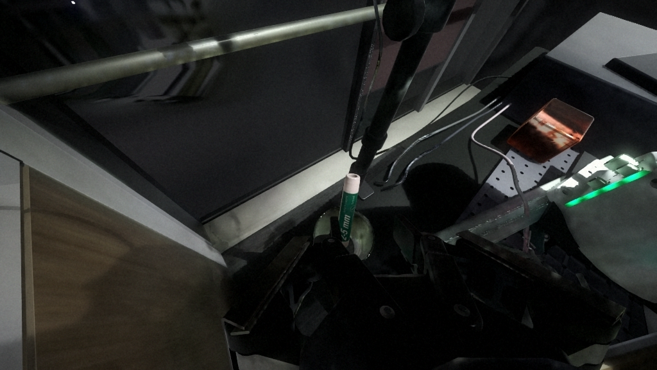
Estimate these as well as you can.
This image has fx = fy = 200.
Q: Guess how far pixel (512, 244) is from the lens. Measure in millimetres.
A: 288 millimetres
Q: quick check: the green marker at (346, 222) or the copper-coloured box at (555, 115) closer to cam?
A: the green marker
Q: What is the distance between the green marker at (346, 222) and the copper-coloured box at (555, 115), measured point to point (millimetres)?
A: 432 millimetres
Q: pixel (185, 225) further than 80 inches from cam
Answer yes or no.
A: no
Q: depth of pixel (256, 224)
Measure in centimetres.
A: 119.1 centimetres
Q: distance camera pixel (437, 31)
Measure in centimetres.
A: 15.3 centimetres
